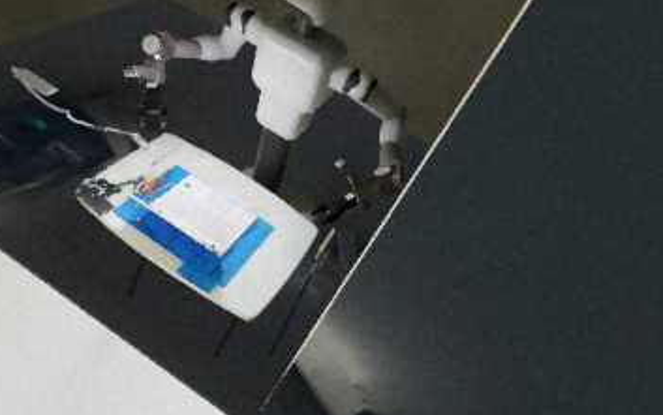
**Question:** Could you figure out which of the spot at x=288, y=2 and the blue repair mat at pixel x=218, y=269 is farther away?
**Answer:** the blue repair mat at pixel x=218, y=269

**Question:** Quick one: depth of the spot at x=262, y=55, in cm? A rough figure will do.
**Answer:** 129cm

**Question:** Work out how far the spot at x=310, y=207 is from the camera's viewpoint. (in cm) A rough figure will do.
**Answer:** 214cm

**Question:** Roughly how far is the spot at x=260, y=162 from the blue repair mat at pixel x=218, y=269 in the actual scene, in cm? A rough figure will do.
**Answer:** 52cm

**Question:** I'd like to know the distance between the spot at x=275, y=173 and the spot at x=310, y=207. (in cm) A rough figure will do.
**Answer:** 50cm

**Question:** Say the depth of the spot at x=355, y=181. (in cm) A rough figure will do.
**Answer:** 131cm

